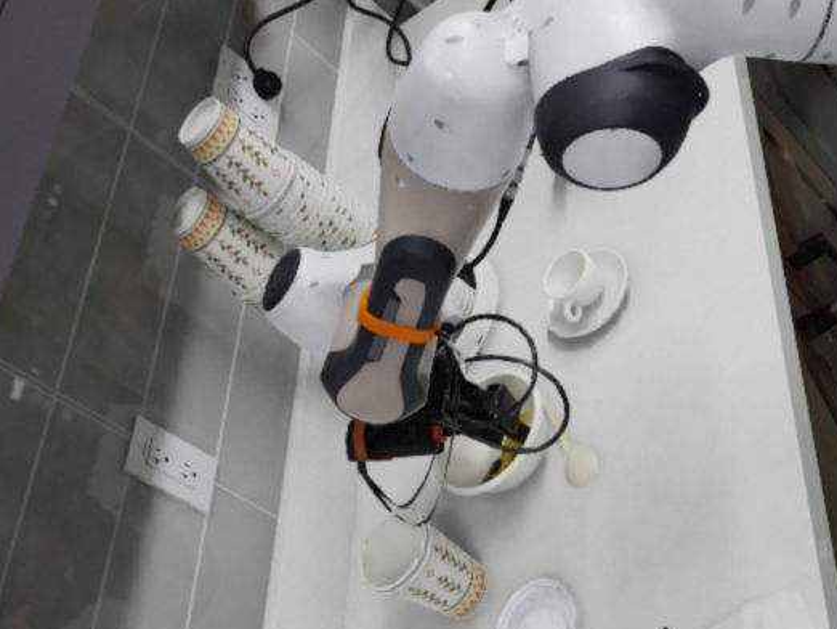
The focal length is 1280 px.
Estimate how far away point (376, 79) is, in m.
2.065
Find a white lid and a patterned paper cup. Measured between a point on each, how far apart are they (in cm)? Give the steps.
White lid: at (542, 623), depth ≈ 128.4 cm
Patterned paper cup: at (430, 583), depth ≈ 130.4 cm
Offset across the image ≈ 11.9 cm
Depth offset = 130.4 - 128.4 = 2.0 cm
Total distance = sqrt(offset across the image^2 + depth offset^2) = sqrt(11.9^2 + 2.0^2) = 12.1 cm
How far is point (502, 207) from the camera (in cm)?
108.9
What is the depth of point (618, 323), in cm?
144.9
